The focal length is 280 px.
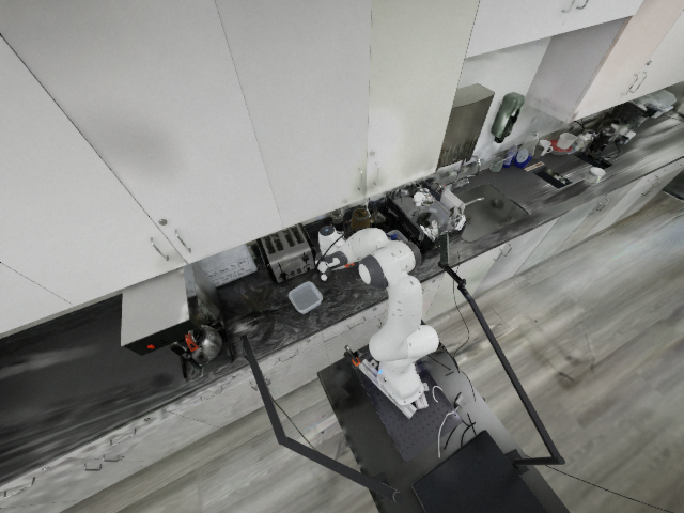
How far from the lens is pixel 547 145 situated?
2.13m

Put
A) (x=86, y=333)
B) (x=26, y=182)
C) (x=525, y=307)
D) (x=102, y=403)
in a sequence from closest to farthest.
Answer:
(x=26, y=182) → (x=102, y=403) → (x=86, y=333) → (x=525, y=307)

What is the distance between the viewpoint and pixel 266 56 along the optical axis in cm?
73.2

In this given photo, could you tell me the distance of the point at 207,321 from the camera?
137.6 cm

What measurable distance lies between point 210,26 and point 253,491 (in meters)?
2.24

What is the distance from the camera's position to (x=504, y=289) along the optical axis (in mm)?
2470

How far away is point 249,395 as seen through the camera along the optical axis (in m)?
1.63

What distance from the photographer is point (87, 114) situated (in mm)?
655

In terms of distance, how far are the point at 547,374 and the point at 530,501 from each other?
1.29m

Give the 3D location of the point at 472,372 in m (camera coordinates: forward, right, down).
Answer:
(2.054, 0.971, 0.860)

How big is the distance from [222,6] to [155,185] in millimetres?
502

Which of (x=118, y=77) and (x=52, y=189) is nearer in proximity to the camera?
(x=118, y=77)

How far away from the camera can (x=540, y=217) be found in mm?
1792

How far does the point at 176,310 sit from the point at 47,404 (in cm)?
89.0

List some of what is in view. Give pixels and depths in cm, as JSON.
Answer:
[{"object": "box-shaped appliance", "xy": [145, 312], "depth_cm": 98.8}, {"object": "base cabinet door", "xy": [187, 433], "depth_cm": 161.1}, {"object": "translucent plastic container", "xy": [309, 293], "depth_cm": 151.9}, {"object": "wall cupboard door", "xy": [280, 75], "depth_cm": 77.8}]

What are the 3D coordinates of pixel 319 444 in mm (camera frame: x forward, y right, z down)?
(1825, -151, 1236)

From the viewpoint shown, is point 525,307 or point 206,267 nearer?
point 206,267

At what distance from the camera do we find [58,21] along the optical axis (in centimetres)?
54.1
